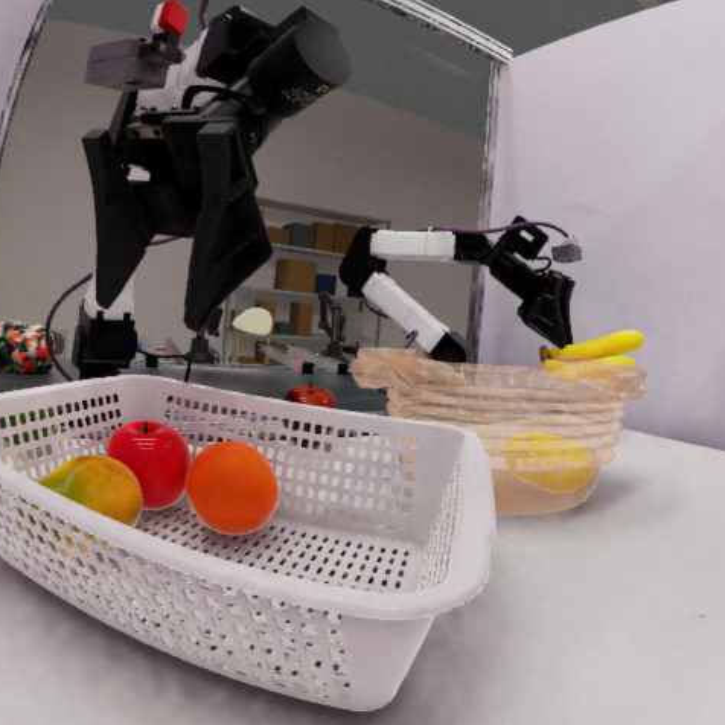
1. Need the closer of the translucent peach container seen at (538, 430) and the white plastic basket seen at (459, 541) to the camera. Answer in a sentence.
In the depth comparison of the translucent peach container seen at (538, 430) and the white plastic basket seen at (459, 541), the closer one is the white plastic basket.
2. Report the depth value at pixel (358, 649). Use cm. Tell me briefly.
The range from the camera to pixel (358, 649) is 16.6 centimetres.
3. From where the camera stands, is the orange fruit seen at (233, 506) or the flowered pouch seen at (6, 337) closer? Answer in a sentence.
The nearer to the camera, of the orange fruit seen at (233, 506) and the flowered pouch seen at (6, 337), is the orange fruit.
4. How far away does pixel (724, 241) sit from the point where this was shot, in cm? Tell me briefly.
Pixel (724, 241) sits 67.0 centimetres from the camera.
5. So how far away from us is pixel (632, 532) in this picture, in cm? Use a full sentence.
The distance between the camera and pixel (632, 532) comes out to 39.1 centimetres.
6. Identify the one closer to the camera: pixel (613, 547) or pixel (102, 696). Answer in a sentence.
Between pixel (613, 547) and pixel (102, 696), the one that comes first in depth is pixel (102, 696).
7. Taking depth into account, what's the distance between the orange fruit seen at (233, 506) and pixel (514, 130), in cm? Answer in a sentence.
distance from the orange fruit seen at (233, 506) to pixel (514, 130) is roughly 121.4 centimetres
